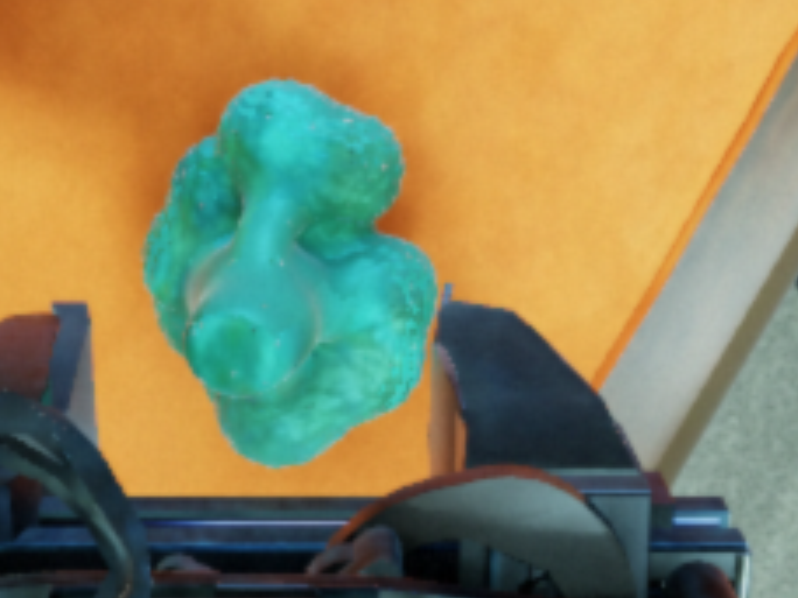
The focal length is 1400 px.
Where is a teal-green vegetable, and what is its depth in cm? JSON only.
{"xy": [250, 305], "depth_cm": 18.8}
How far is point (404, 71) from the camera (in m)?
0.23
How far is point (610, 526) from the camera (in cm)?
12.4
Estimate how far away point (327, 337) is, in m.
0.21
